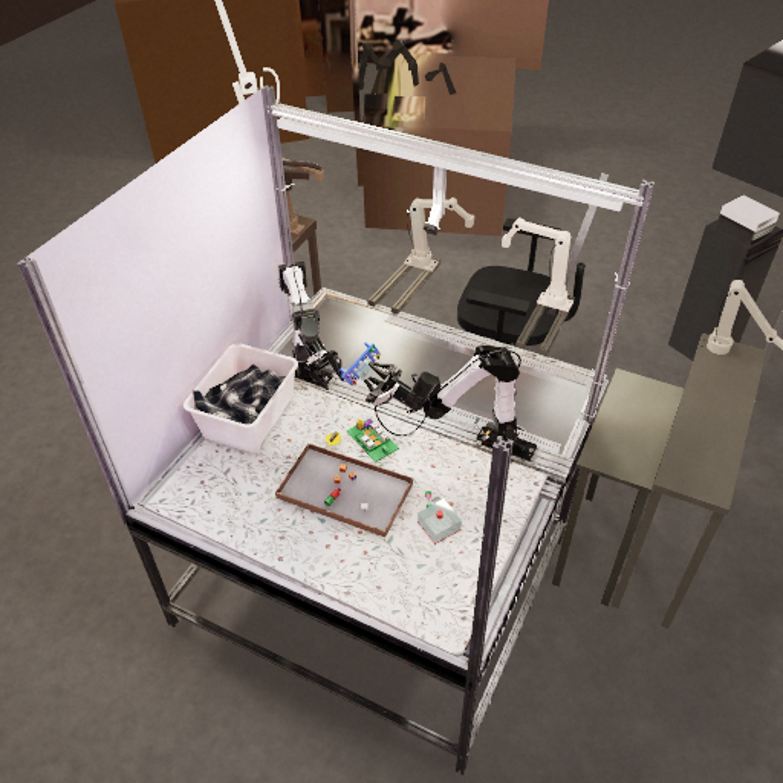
Question: 4.7 centimetres wide hole, the cover at 439,514 pass or not
True or false?
Answer: False

Question: How far is the plastic bin at 234,363 located from the cover at 439,514?
Answer: 97 centimetres

Question: how far away is the cover at 439,514 from the camera in this shot
Answer: 239 centimetres

